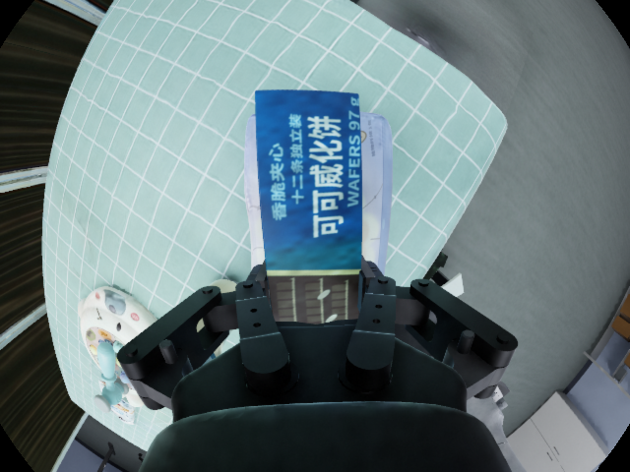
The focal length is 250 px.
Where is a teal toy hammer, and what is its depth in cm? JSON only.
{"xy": [109, 392], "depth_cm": 25.7}
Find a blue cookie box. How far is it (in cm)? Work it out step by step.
Position in the image: (311, 166)
Endpoints: (259, 207), (362, 204)
Size in the image = sqrt((362 - 259)^2 + (207 - 204)^2) = 103 px
True size: about 4.7 cm
Depth = focal length * true size / size in the image = 250 * 4.7 / 103 = 11.4 cm
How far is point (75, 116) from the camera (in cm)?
22.5
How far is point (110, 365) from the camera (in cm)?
26.0
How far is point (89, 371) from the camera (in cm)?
37.2
